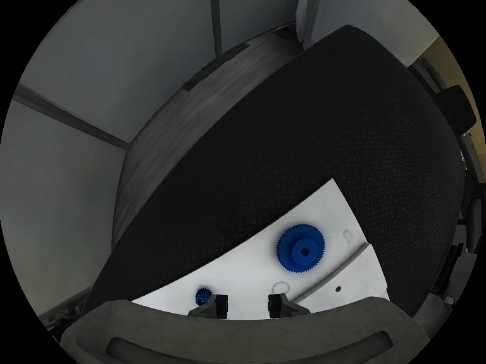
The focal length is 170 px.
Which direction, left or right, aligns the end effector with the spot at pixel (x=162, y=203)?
Left
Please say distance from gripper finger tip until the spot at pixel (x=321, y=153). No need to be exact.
8in
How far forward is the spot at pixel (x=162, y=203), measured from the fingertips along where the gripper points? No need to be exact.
3in
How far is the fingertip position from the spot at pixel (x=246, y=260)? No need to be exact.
3in
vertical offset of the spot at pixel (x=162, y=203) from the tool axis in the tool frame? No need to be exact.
Up: 3in
